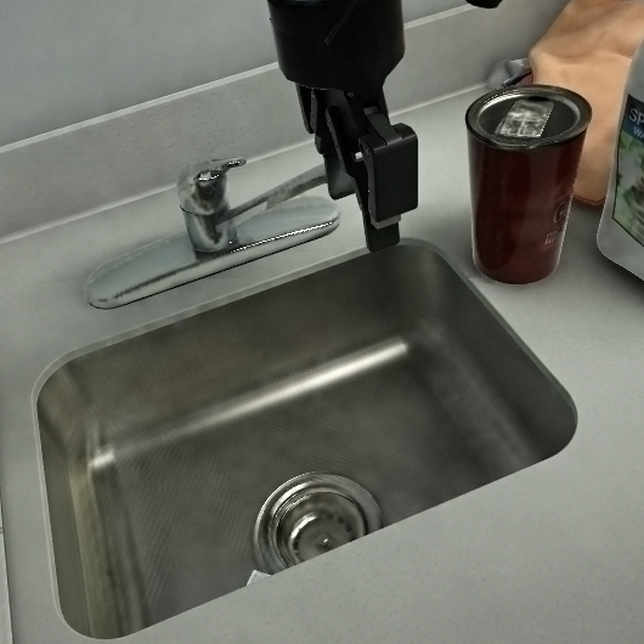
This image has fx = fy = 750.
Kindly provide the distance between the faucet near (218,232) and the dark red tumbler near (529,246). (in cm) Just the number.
27.2

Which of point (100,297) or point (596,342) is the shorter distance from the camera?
point (596,342)

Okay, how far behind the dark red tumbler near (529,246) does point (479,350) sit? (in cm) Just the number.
11.2

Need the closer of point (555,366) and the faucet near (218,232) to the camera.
point (555,366)

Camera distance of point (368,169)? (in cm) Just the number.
41.6

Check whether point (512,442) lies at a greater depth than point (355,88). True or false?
True.

